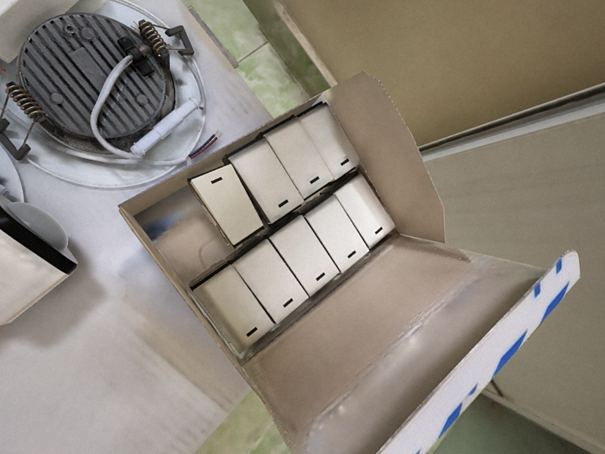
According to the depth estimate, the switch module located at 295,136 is 7 inches from the camera.
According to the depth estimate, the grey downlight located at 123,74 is 7 inches from the camera.
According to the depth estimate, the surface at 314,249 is 7 inches from the camera.
